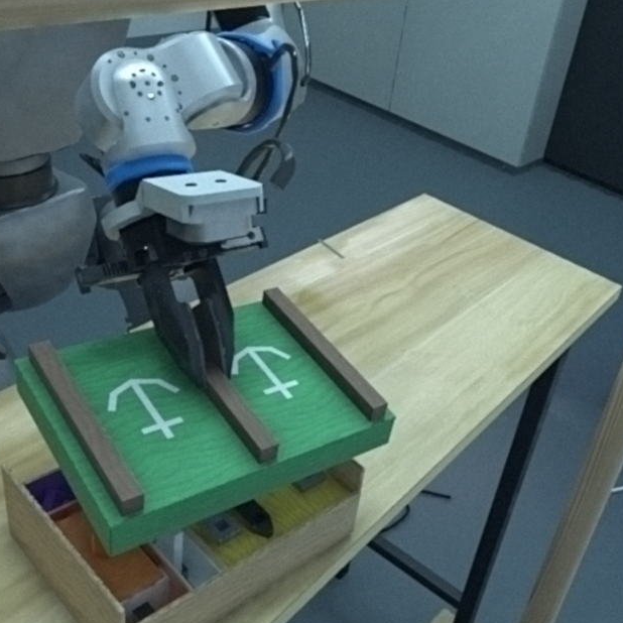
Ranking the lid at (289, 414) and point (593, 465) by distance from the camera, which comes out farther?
Point (593, 465)
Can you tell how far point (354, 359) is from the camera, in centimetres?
74.5 cm
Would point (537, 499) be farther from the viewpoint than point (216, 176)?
Yes
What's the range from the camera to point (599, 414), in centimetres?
179.1 cm
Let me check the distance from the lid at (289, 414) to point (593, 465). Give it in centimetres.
56.1 cm
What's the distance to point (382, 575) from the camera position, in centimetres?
136.8 cm
